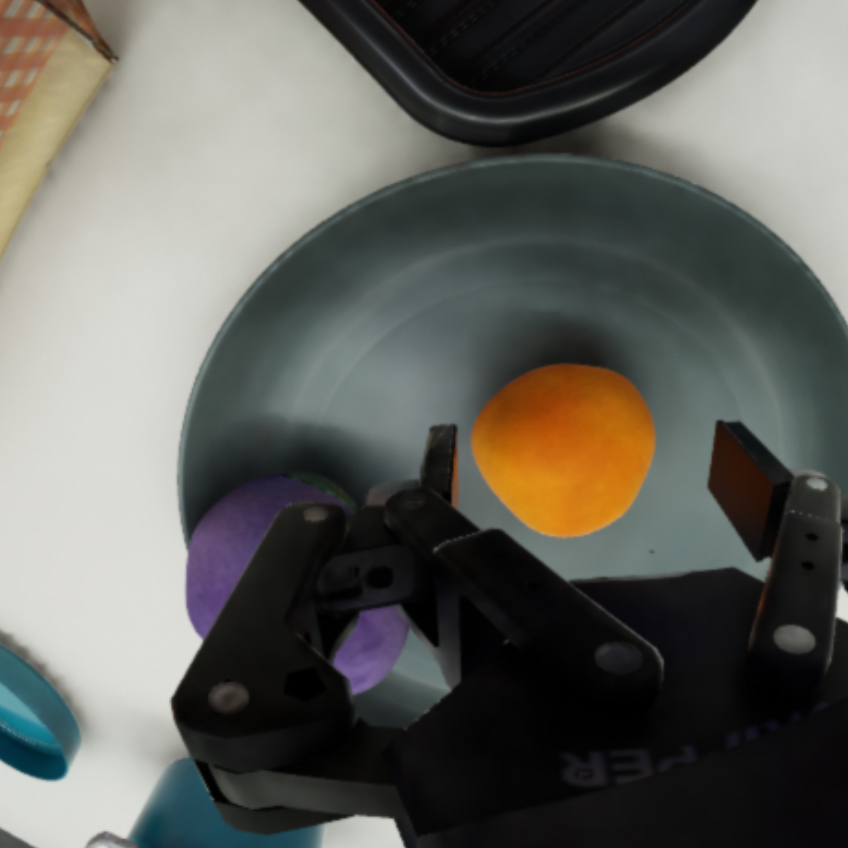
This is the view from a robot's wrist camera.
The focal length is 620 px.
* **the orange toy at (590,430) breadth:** 2.1 inches
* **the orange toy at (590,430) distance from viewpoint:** 6.7 inches
